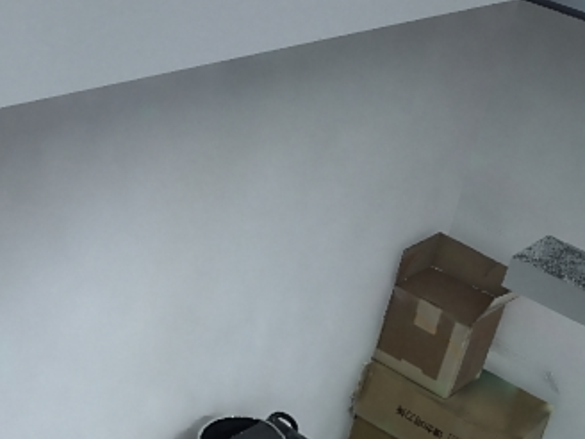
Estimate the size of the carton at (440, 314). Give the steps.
Actual size ~ 44.9 cm
Edge pixels: (408, 379), (474, 248)
Apparent size = sqrt((474 - 408)**2 + (379 - 248)**2) = 147 px
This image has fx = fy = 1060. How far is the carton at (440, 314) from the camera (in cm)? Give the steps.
Distance from the camera = focal length * actual size / apparent size = 1060 * 44.9 / 147 = 323.8 cm
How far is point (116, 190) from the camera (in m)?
2.00
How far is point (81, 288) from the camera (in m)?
2.05
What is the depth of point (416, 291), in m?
3.17
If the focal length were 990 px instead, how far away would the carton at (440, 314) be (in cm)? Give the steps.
Distance from the camera = focal length * actual size / apparent size = 990 * 44.9 / 147 = 302.4 cm
